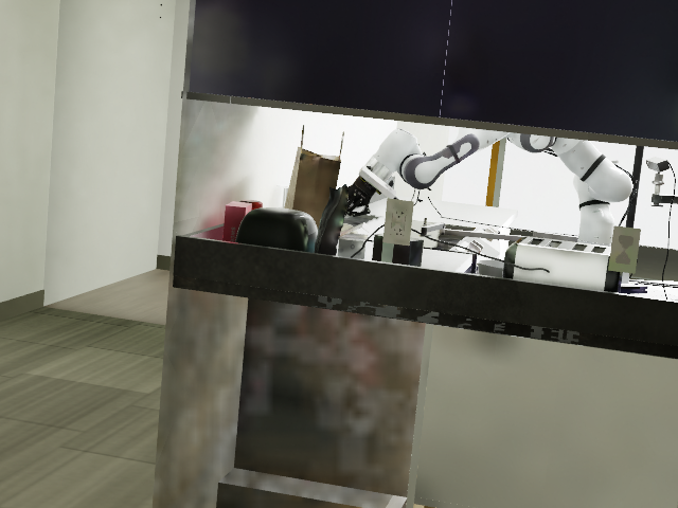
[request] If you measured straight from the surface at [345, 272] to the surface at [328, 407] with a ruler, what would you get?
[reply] Looks like 0.89 metres.
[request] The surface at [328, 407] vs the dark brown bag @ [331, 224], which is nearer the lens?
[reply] Going with the dark brown bag @ [331, 224].
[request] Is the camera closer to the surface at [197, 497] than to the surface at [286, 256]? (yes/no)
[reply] no
